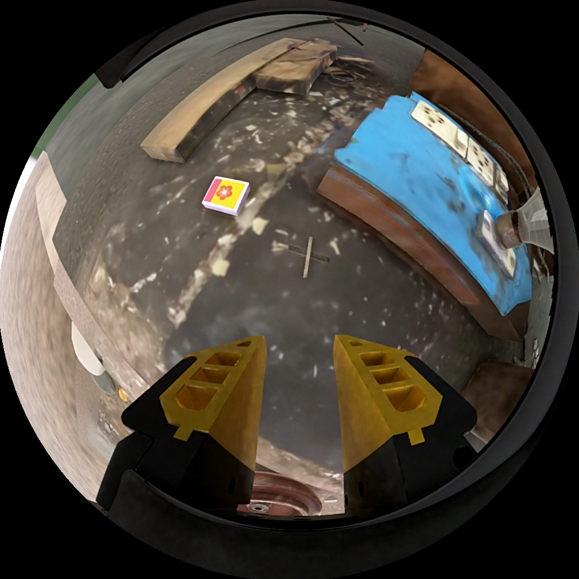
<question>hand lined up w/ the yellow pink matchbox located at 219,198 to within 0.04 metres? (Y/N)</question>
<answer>N</answer>
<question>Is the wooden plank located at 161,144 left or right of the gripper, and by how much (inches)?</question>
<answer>left 5.3</answer>
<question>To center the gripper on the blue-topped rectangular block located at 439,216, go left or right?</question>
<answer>right</answer>
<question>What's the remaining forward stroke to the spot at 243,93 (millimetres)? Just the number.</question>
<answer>191</answer>
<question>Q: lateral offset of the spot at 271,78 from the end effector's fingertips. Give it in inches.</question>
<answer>left 1.3</answer>
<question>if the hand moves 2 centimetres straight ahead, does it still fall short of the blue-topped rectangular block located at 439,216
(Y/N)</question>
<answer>Y</answer>
